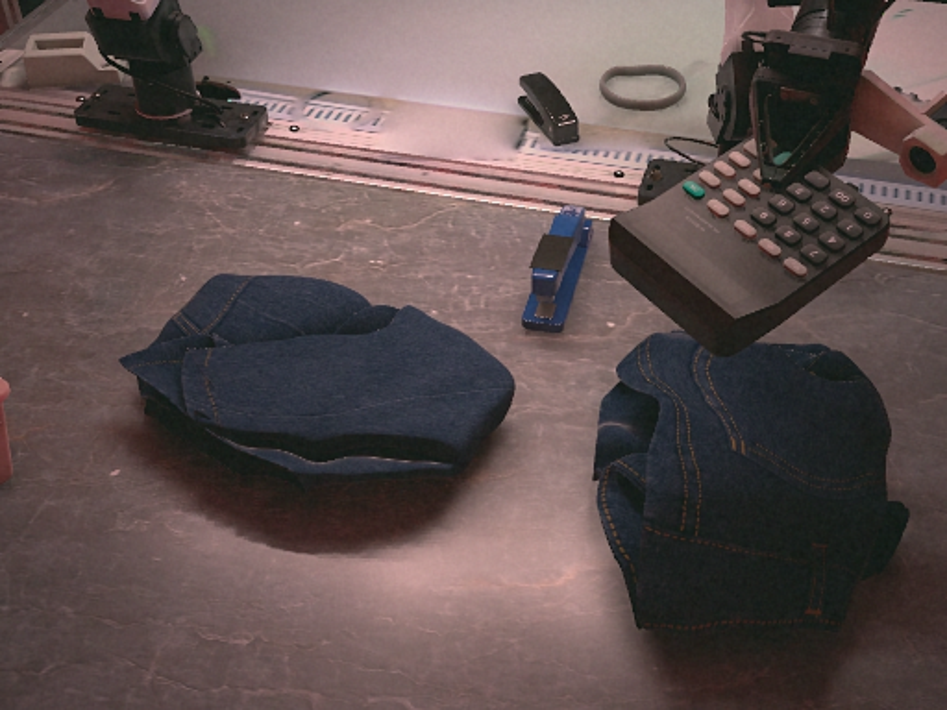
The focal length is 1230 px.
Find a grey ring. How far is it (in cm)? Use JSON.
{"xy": [664, 102], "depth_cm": 131.9}
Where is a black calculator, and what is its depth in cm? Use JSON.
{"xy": [690, 261], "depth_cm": 74.7}
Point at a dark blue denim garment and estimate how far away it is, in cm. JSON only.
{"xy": [330, 413], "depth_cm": 90.5}
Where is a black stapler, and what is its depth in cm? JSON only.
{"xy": [550, 102], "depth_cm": 127.6}
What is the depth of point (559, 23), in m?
1.494
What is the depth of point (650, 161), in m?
1.203
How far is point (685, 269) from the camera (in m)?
0.740
